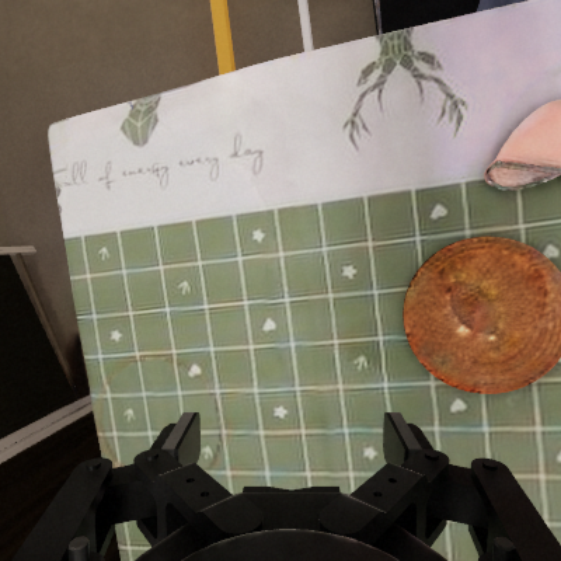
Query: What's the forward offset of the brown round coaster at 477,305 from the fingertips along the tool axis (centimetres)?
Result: 22.0 centimetres.
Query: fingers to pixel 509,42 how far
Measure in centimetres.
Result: 39.9 centimetres.
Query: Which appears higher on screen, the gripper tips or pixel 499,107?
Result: Pixel 499,107.
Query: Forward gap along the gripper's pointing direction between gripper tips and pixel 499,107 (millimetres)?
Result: 223 millimetres.
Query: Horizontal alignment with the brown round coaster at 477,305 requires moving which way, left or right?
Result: Right.
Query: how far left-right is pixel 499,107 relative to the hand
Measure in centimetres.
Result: 19.4 centimetres right.
